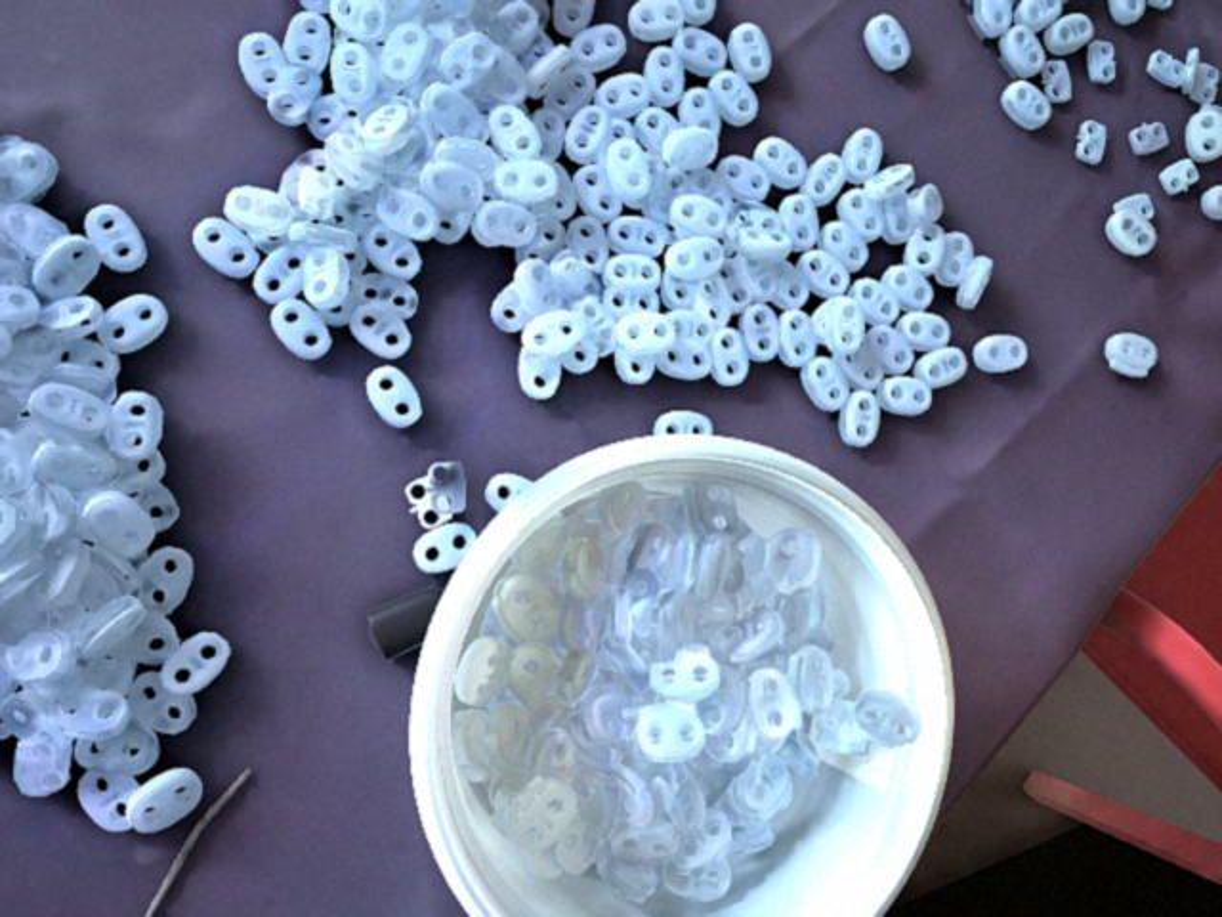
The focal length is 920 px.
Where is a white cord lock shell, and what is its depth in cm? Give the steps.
Location: (1116, 235)
Edges: (1113, 215), (1149, 251)
Span in the image = √((1149 − 1113)² + (251 − 215)²) = 51 px
True span ≈ 2.3 cm
Depth = focal length × true span / span in the image = 920 × 2.3 / 51 = 41.5 cm
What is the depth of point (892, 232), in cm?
37.5
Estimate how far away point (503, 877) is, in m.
0.27
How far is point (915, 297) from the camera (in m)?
0.38
